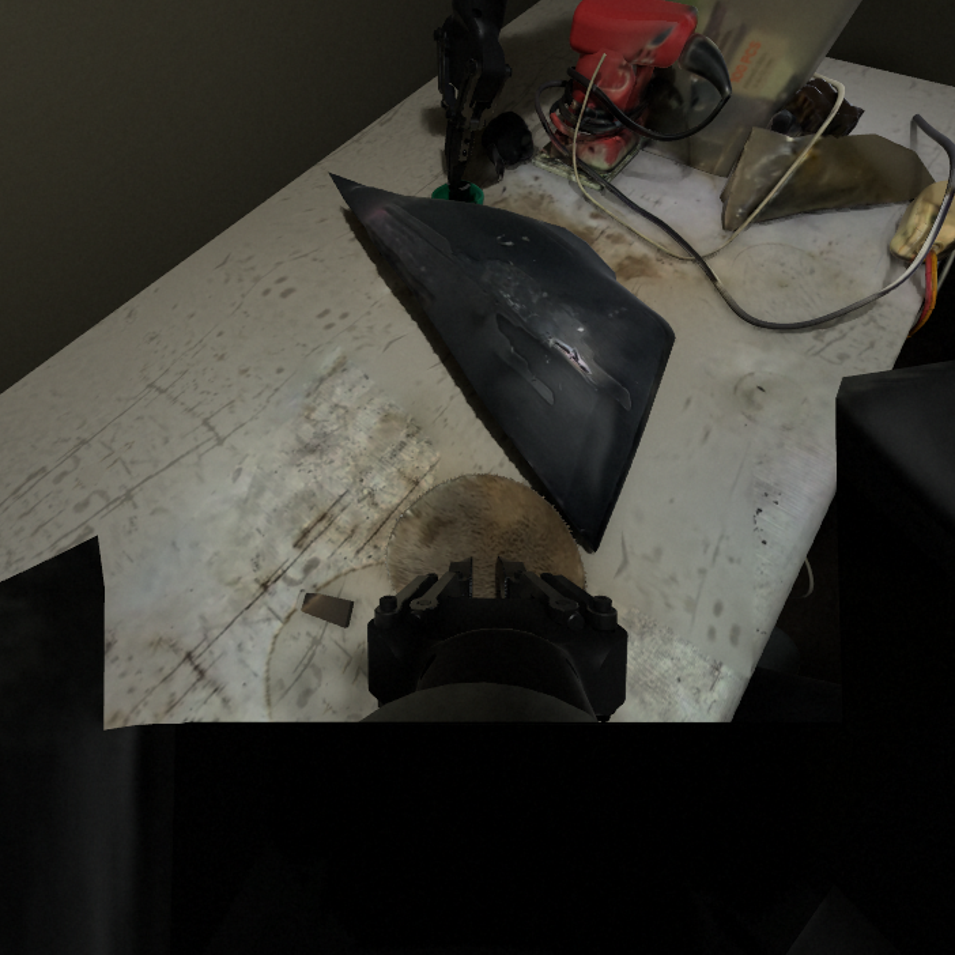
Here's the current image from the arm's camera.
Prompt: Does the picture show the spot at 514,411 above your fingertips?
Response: Yes.

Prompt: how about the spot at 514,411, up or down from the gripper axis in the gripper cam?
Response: Shift up, then it points at the spot at 514,411.

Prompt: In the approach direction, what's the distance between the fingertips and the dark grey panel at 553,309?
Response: I'd say 5.5 cm.

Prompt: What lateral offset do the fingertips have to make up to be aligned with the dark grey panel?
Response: Maybe 5.6 cm right.

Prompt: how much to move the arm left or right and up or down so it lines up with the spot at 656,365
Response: About 13.7 cm right and 14.6 cm up.

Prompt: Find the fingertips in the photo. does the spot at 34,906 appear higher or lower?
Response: The spot at 34,906 is lower in the photo.

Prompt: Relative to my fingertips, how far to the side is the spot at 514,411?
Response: Approximately 2.5 cm right.

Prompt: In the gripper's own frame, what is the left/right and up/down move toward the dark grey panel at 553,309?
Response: The in-plane displacement from the gripper axis to the dark grey panel at 553,309 amounts to 5.6 cm right and 19.3 cm up.

